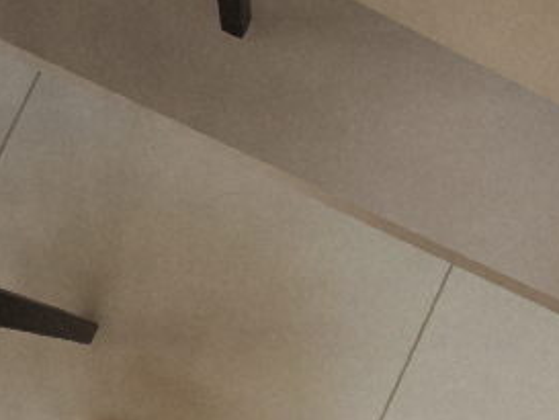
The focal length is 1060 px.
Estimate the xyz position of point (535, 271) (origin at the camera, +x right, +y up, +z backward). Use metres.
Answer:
(0.210, -0.051, -0.864)

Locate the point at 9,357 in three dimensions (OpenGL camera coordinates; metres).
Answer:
(-0.234, -0.127, -0.907)

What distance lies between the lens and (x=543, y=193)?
0.874 meters

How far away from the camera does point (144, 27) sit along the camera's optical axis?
893 mm

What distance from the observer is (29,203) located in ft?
3.049

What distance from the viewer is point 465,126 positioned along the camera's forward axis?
0.883m

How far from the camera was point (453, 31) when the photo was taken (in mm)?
849

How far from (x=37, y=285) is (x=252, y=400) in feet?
0.694

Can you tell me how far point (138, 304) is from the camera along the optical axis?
3.005 feet

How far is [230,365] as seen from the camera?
2.980ft

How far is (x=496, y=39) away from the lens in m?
0.817

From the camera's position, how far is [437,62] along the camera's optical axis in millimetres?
891

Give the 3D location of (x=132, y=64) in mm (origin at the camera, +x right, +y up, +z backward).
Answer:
(-121, 119, -888)
